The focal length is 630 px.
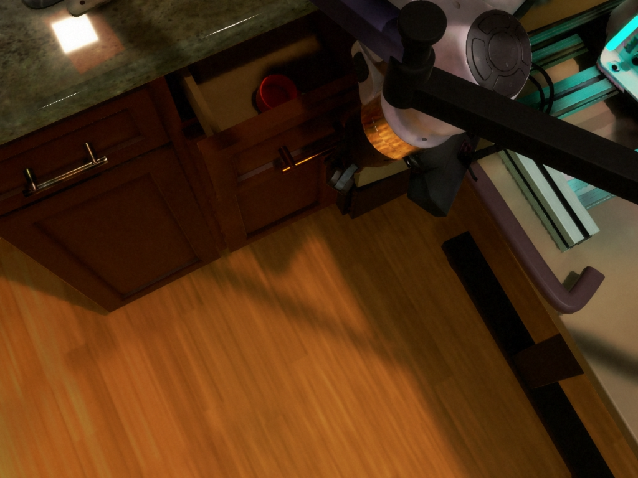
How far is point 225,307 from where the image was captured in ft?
5.057

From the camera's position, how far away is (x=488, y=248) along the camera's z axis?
5.262 ft

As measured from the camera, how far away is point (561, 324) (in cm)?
77.2

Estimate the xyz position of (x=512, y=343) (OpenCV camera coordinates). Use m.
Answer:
(0.433, 0.234, 1.411)

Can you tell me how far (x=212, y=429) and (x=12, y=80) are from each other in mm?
984

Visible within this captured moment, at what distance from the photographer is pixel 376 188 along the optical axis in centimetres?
144.0

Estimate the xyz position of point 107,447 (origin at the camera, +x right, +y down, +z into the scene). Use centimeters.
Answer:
(-48.2, 47.4, 143.5)

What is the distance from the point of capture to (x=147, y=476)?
1.418 metres

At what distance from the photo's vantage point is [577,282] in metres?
0.742

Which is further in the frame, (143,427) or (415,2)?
(143,427)

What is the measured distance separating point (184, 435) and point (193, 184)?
656 millimetres

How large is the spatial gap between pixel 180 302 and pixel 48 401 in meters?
0.374

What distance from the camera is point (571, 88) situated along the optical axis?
0.829 metres

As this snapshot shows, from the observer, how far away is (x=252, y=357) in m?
1.505

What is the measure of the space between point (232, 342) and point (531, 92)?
935mm

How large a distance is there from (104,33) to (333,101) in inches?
10.76

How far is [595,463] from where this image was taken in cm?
133.3

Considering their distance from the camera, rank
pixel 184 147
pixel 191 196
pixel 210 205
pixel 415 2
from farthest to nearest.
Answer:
pixel 210 205 → pixel 191 196 → pixel 184 147 → pixel 415 2

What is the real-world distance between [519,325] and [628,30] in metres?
0.790

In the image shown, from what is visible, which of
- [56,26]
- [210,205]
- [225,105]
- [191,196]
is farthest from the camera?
[210,205]

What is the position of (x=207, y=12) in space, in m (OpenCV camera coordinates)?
(-0.127, -0.259, 0.720)

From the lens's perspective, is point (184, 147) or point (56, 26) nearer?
point (56, 26)

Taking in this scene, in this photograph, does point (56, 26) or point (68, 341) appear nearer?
point (56, 26)
